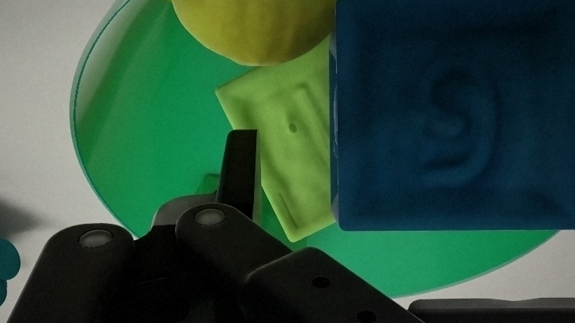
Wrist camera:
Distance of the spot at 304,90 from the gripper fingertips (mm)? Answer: 52 mm
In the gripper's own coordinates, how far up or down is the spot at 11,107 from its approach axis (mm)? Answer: 43 mm down
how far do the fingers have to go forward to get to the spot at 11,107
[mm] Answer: 123 mm
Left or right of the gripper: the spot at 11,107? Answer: left
